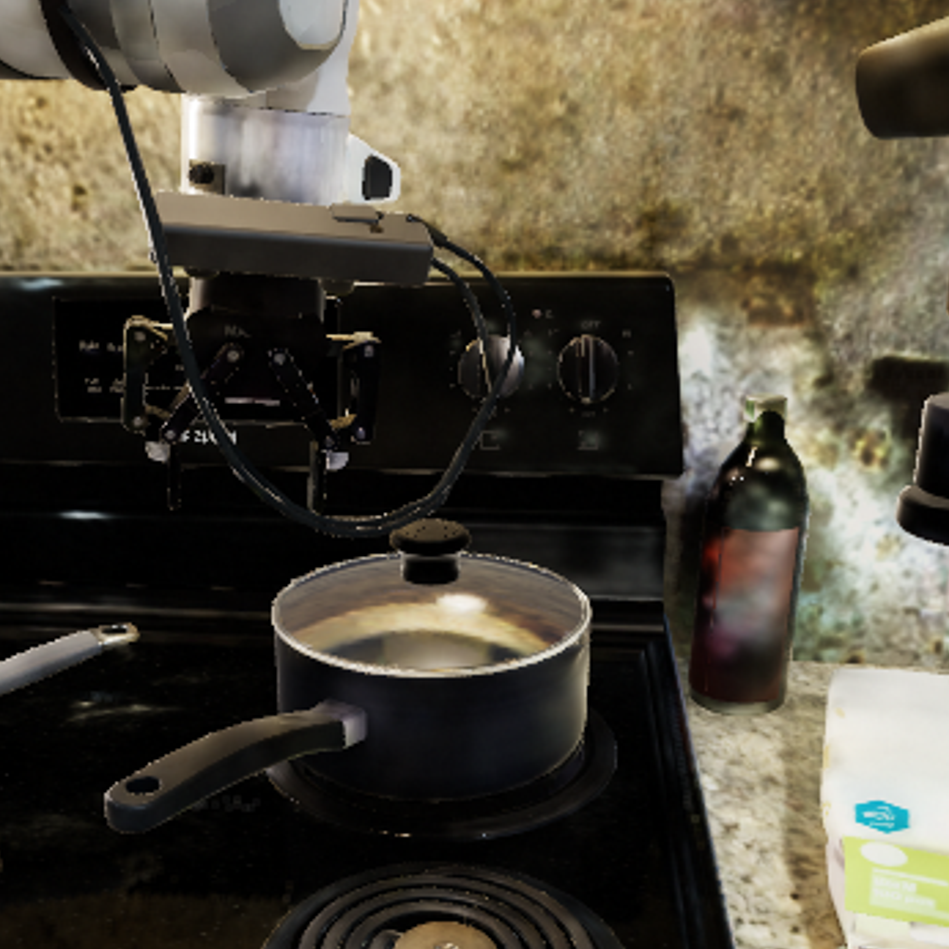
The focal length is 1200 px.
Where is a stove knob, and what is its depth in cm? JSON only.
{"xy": [596, 371], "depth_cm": 89.9}
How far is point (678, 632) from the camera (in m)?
1.070
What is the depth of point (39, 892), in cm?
67.7
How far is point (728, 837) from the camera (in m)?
0.807
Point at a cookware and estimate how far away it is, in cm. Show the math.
Position in the image: (360, 615)
Opposite edges: (277, 597), (584, 597)
Apparent size = 584 − 277 = 307 px
Real size ≈ 20.1 cm
Depth = focal length × real size / apparent size = 1200 × 20.1 / 307 = 78.6 cm
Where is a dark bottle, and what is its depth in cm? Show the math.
Position in the image: (739, 626)
Opposite edges: (736, 715), (766, 411)
Apparent size = √((766 − 736)² + (715 − 411)²) = 305 px
Real size ≈ 24.2 cm
Depth = focal length × real size / apparent size = 1200 × 24.2 / 305 = 95.2 cm
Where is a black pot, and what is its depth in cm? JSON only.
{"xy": [421, 730], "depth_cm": 70.0}
